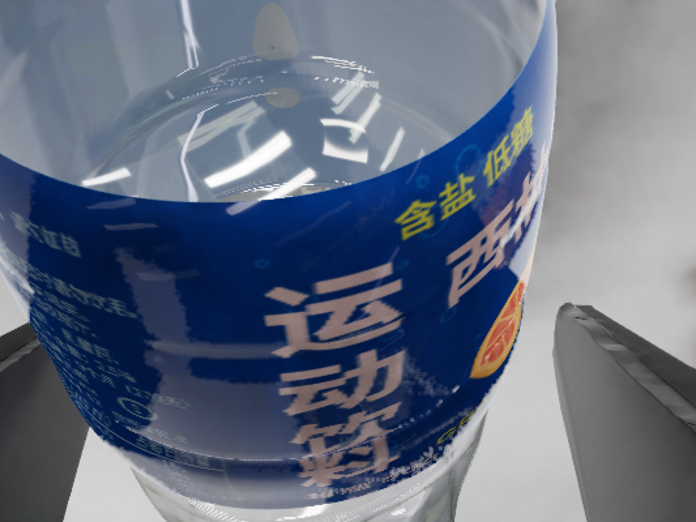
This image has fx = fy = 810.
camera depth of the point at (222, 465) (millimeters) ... 95
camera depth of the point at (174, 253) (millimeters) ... 63
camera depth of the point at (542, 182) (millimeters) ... 86
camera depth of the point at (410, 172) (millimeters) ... 62
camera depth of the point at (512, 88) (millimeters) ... 66
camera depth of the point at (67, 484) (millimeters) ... 136
